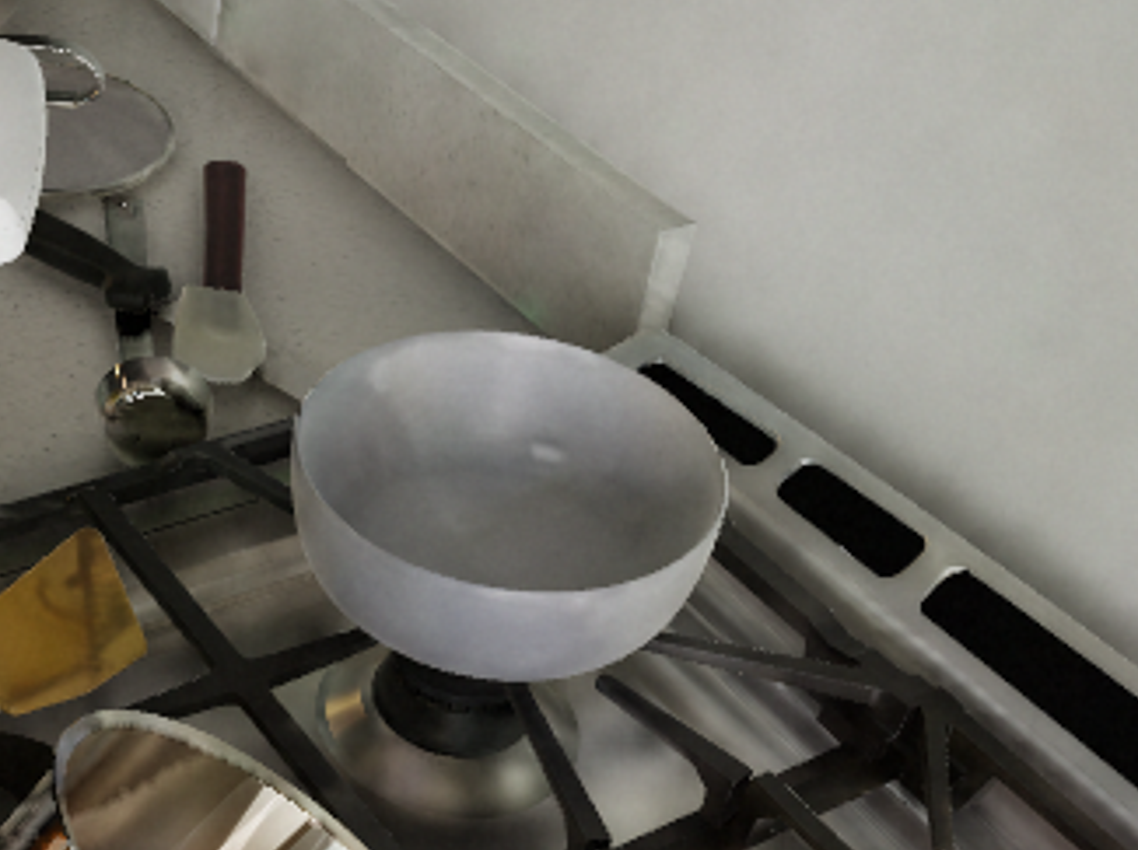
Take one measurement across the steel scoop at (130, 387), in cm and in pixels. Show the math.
Actual size ≈ 4.8 cm
Edges: (94, 402), (189, 365)
Apparent size = sqrt((189 - 94)^2 + (402 - 365)^2) = 102 px
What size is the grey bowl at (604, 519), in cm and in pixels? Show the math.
Actual size ≈ 17.8 cm
Edges: (294, 507), (724, 507)
Apparent size = 724 - 294 = 430 px
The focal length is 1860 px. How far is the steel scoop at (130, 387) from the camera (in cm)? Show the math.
Distance from the camera = focal length * actual size / apparent size = 1860 * 4.8 / 102 = 87.5 cm
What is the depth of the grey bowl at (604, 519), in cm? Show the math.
Distance from the camera = focal length * actual size / apparent size = 1860 * 17.8 / 430 = 77.0 cm
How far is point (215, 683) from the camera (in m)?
0.73
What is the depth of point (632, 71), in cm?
96.2
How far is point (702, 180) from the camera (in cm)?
93.9
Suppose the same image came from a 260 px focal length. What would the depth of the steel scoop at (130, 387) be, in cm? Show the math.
Distance from the camera = focal length * actual size / apparent size = 260 * 4.8 / 102 = 12.2 cm
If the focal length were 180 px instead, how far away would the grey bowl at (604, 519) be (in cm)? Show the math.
Distance from the camera = focal length * actual size / apparent size = 180 * 17.8 / 430 = 7.5 cm
